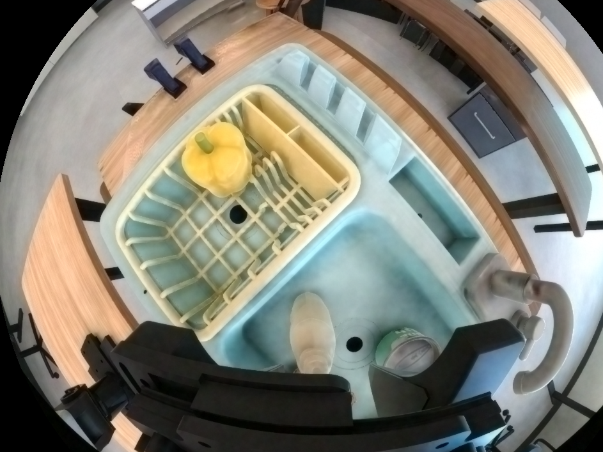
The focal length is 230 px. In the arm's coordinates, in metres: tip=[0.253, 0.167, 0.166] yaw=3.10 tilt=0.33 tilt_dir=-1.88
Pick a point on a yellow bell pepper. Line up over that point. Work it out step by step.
Yellow bell pepper: pixel (223, 154)
Spot straight below the gripper: (320, 333)
Gap right in the image ≈ -0.067 m
Gap up in the image ≈ 0.146 m
Image right, in the arm's axes = (cos(yaw), sin(yaw)) = (cos(3.10), sin(3.10)) = (-0.999, 0.042)
Image up, in the arm's axes = (-sin(yaw), cos(yaw)) = (-0.042, -0.999)
Move = gap right · image right + gap up · image up = -0.067 · (-0.999, 0.042) + 0.146 · (-0.042, -0.999) = (0.061, -0.149) m
Target = tip + move = (0.253, 0.167) + (0.061, -0.149) = (0.314, 0.018) m
Distance to move = √(0.061² + (-0.149)²) = 0.161 m
Already lined up (within 0.02 m)? 0.161 ≥ 0.02, so no
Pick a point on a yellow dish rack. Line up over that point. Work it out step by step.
Yellow dish rack: pixel (321, 177)
Spot straight below the gripper: (320, 333)
Gap right in the image ≈ -0.002 m
Gap up in the image ≈ 0.136 m
Image right, in the arm's axes = (cos(yaw), sin(yaw)) = (cos(3.10), sin(3.10)) = (-0.999, 0.042)
Image up, in the arm's axes = (-sin(yaw), cos(yaw)) = (-0.042, -0.999)
Move = gap right · image right + gap up · image up = -0.002 · (-0.999, 0.042) + 0.136 · (-0.042, -0.999) = (-0.004, -0.136) m
Target = tip + move = (0.253, 0.167) + (-0.004, -0.136) = (0.249, 0.031) m
Distance to move = √((-0.004)² + (-0.136)²) = 0.136 m
Already lined up (within 0.02 m)? 0.136 ≥ 0.02, so no
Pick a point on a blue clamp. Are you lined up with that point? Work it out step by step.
Blue clamp: pixel (181, 46)
Spot straight below the gripper: (320, 333)
Gap right in the image ≈ -0.191 m
Gap up in the image ≈ 0.354 m
Image right, in the arm's axes = (cos(yaw), sin(yaw)) = (cos(3.10), sin(3.10)) = (-0.999, 0.042)
Image up, in the arm's axes = (-sin(yaw), cos(yaw)) = (-0.042, -0.999)
Move = gap right · image right + gap up · image up = -0.191 · (-0.999, 0.042) + 0.354 · (-0.042, -0.999) = (0.176, -0.362) m
Target = tip + move = (0.253, 0.167) + (0.176, -0.362) = (0.429, -0.195) m
Distance to move = √(0.176² + (-0.362)²) = 0.403 m
Lined up (within 0.02 m)? 0.403 ≥ 0.02, so no
